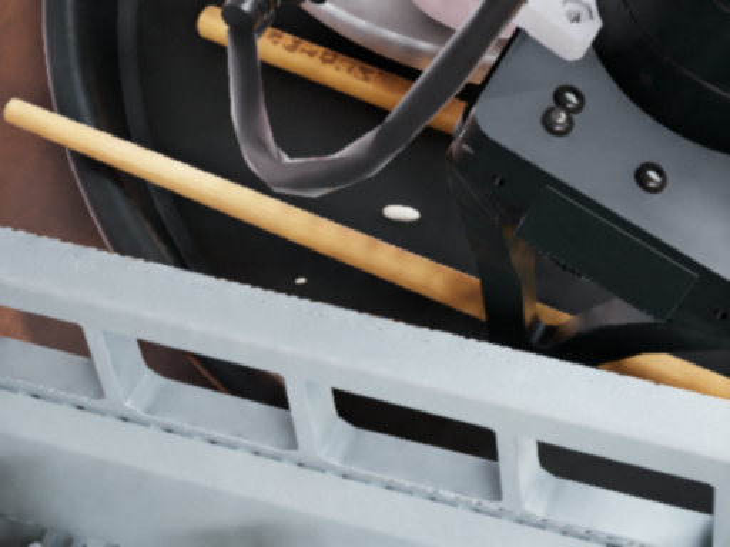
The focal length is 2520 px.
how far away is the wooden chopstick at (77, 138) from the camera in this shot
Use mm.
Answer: 559 millimeters
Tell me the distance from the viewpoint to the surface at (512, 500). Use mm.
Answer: 453 millimeters
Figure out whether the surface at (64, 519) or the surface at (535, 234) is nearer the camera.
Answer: the surface at (535, 234)
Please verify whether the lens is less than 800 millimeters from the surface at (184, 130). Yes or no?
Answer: yes
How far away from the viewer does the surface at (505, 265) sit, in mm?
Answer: 493 millimeters
